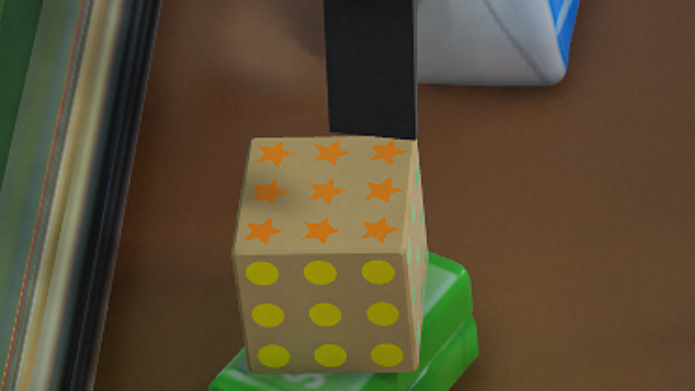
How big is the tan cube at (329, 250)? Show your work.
Actual span ≈ 7.4 cm
Endpoints: (327, 137), (332, 371)
Span in the image = sqrt((332 - 327)^2 + (371 - 137)^2) = 234 px
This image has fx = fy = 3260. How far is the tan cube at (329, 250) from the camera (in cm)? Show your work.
Depth = focal length * actual span / span in the image = 3260 * 7.4 / 234 = 103.1 cm
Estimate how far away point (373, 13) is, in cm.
93.7
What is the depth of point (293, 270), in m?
1.01
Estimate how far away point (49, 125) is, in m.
1.14
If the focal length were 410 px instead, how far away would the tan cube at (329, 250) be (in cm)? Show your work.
Depth = focal length * actual span / span in the image = 410 * 7.4 / 234 = 13.0 cm
